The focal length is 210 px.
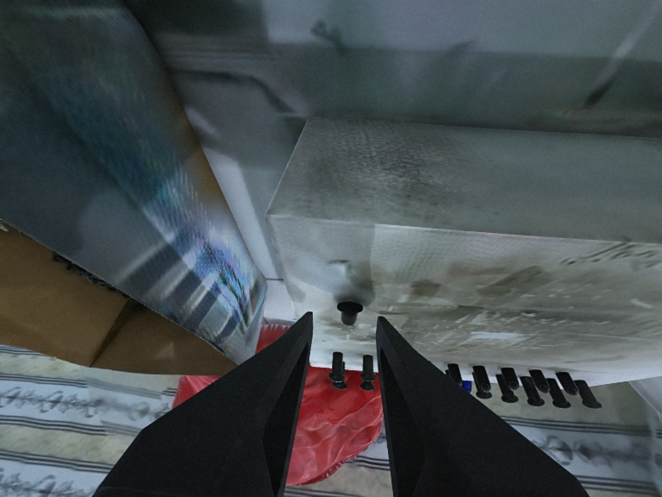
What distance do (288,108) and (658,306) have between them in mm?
218

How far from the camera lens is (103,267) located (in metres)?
0.10

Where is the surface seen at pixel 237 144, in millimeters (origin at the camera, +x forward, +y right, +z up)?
(157, -70, 78)

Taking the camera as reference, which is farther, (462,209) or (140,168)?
(140,168)

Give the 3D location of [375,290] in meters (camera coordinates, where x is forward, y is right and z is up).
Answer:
(0.104, 0.022, -0.021)

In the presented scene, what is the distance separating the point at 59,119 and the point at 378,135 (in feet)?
0.46

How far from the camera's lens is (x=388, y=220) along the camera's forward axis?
0.07 meters

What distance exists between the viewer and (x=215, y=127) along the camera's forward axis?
0.15 meters

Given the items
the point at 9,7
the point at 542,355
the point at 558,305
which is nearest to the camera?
the point at 9,7

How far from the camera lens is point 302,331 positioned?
0.278 feet

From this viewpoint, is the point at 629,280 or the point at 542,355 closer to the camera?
the point at 629,280

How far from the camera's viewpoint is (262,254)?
258 mm

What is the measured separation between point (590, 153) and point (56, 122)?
9.85 inches

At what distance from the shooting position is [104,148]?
0.10m

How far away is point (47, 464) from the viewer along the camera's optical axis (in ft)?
1.41

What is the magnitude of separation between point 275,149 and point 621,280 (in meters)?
0.20

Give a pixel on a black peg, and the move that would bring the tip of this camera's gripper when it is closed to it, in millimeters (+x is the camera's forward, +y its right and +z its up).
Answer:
[531,388], offset (89, 185, -95)

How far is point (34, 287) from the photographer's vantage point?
9.82 inches
